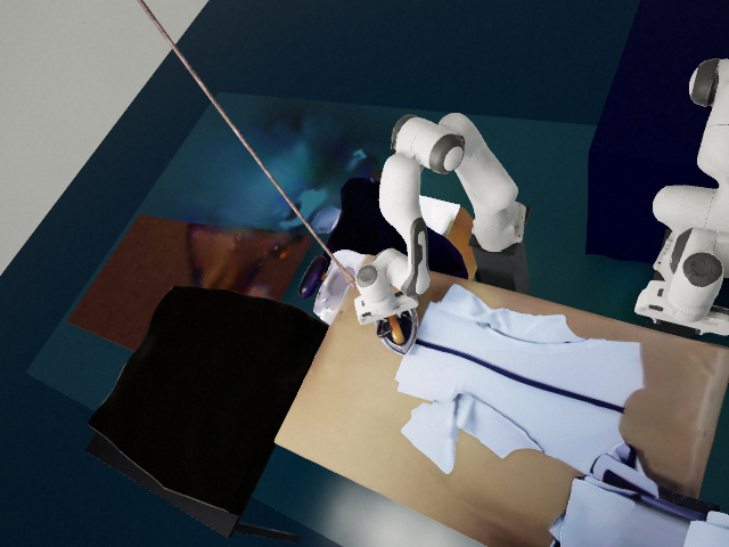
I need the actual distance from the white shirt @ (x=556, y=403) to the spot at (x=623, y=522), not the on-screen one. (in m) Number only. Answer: 0.38
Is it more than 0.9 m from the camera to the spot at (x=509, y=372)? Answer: yes
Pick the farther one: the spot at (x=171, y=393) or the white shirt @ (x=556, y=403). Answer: spot at (x=171, y=393)
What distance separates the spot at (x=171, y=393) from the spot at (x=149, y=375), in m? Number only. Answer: 0.14
